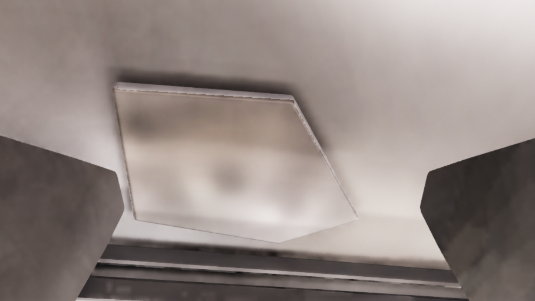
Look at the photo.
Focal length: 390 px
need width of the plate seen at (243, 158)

6.0 cm.

